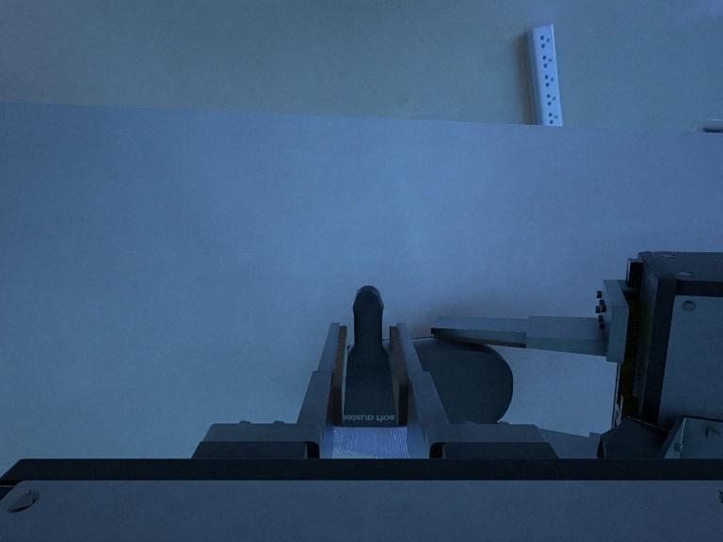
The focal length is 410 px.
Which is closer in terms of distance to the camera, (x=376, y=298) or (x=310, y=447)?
(x=310, y=447)

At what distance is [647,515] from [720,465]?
24 mm

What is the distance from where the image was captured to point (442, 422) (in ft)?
0.34

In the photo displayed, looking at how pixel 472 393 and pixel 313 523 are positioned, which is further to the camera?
pixel 472 393

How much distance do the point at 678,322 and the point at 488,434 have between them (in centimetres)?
11.7

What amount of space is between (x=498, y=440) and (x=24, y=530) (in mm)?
87

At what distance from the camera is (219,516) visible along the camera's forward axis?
0.221 feet

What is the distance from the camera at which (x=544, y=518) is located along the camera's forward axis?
67 mm

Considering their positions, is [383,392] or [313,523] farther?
[383,392]

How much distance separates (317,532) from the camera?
64mm

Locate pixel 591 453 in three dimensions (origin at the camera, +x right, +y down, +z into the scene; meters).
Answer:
(0.118, 0.094, 0.210)

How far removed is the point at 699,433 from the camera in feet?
0.54

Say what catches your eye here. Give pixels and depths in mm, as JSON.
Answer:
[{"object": "long white power strip", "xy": [545, 62], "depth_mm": 890}]

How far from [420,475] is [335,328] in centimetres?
9.6

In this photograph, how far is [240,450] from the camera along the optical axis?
0.09 m

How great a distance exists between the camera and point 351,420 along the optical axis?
19.1 cm

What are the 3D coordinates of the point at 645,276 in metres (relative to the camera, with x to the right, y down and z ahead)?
(0.123, 0.002, 0.177)

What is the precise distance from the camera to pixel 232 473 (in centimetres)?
7.6
